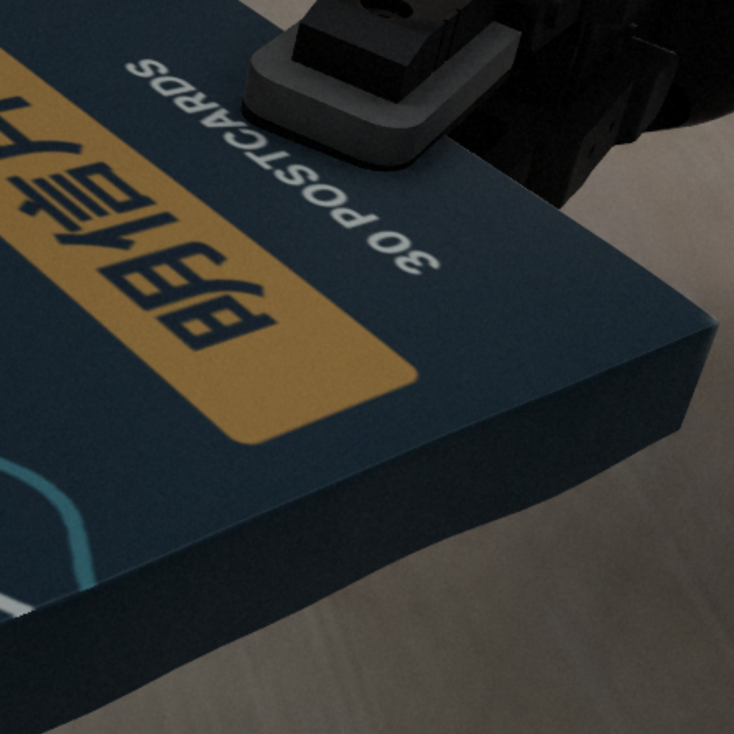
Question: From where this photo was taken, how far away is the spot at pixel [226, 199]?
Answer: 22.4 centimeters.

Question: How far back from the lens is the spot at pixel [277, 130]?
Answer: 23.9 centimeters.

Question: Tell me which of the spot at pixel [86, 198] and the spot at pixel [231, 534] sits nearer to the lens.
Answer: The spot at pixel [231, 534].

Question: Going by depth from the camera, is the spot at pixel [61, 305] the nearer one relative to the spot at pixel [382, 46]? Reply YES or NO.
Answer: YES.

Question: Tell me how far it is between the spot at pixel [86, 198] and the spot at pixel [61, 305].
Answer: 2.1 centimeters.

